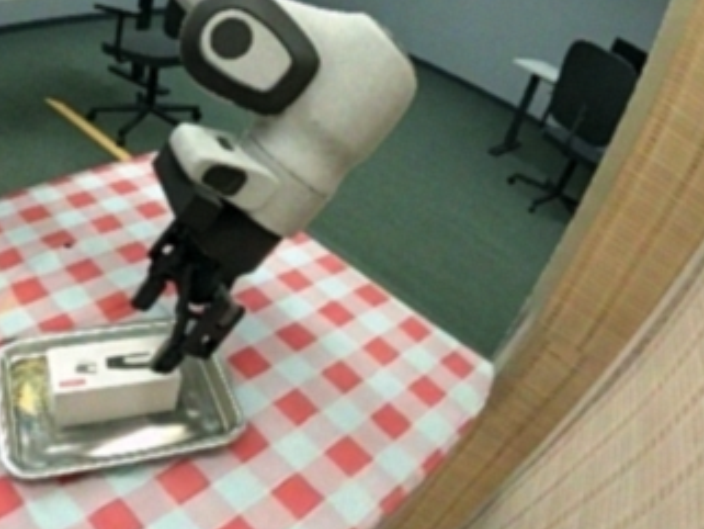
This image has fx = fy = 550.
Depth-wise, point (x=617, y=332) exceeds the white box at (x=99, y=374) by 0.361 m.
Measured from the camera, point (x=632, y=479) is 0.388 m away.
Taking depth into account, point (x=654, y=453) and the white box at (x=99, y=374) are 0.487 m apart.
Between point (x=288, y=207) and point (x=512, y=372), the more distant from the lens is point (x=512, y=372).
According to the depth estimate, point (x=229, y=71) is 0.377 m from the camera.
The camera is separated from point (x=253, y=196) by 0.405 m.
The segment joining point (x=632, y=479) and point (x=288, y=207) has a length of 0.349 m.
